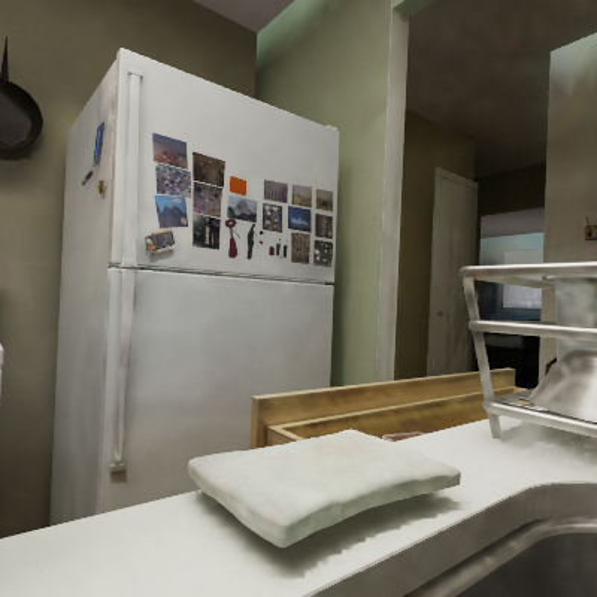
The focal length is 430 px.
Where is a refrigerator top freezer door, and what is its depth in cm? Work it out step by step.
Location: (203, 209)
Endpoints: (217, 272), (231, 91)
Size in the image = √((231 - 217)² + (272 - 91)²) = 182 px
Actual size ≈ 54.2 cm
Depth = focal length × actual size / size in the image = 430 × 54.2 / 182 = 128.1 cm
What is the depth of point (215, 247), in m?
1.238
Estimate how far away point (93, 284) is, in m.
1.227
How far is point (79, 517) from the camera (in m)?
1.244
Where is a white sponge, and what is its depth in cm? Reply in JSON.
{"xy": [263, 481], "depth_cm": 17.2}
